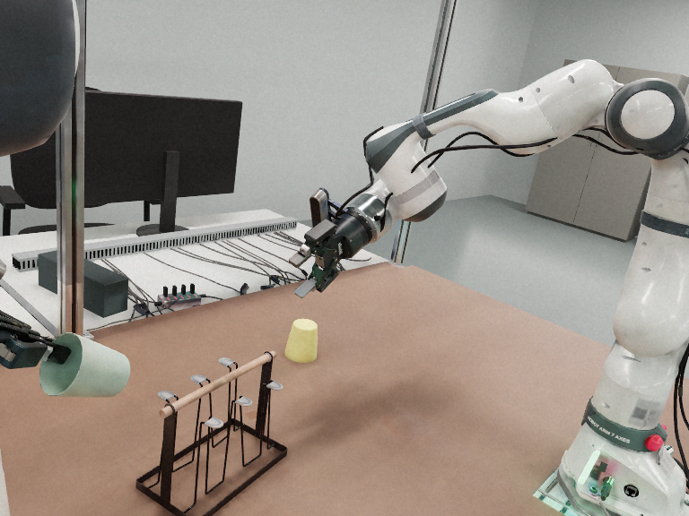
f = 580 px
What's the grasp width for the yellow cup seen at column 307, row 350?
6.8 centimetres.

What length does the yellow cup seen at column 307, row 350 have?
10.1 centimetres.

